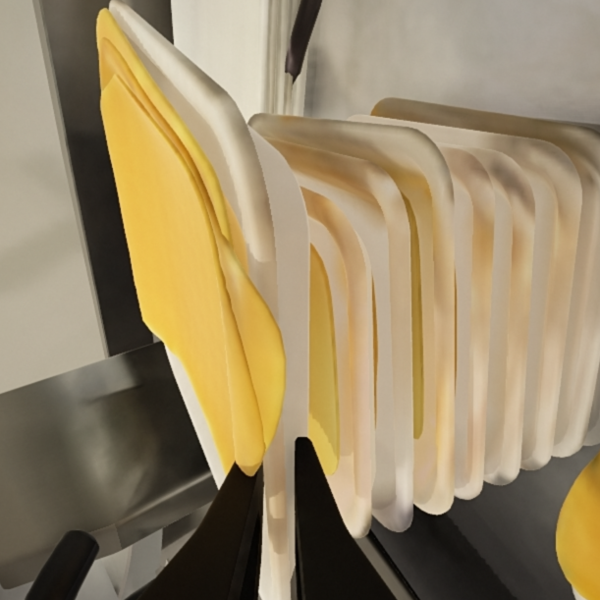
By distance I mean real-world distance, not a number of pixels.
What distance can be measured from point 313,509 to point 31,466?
0.300 meters

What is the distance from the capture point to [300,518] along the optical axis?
0.099 meters

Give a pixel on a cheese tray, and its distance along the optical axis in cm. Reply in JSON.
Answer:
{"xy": [236, 251], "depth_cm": 10.1}

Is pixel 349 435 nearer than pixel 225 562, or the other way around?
pixel 225 562

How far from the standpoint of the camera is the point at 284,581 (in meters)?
0.138

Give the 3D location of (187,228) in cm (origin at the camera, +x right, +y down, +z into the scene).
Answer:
(-3.1, -2.0, 16.2)

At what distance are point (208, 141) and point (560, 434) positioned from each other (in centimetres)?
17.2

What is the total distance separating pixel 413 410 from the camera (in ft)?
0.676

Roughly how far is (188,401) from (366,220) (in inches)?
3.74

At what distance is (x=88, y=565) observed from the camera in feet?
0.982

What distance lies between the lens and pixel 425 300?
7.79 inches

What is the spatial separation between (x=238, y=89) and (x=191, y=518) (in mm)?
337

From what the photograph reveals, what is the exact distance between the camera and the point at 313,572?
0.086 m

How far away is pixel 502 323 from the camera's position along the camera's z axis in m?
0.211

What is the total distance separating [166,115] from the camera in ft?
0.352

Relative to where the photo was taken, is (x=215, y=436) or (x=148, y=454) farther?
(x=148, y=454)

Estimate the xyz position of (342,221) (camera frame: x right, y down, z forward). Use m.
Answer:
(0.011, -0.020, 0.150)

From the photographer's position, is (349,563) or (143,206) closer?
(349,563)
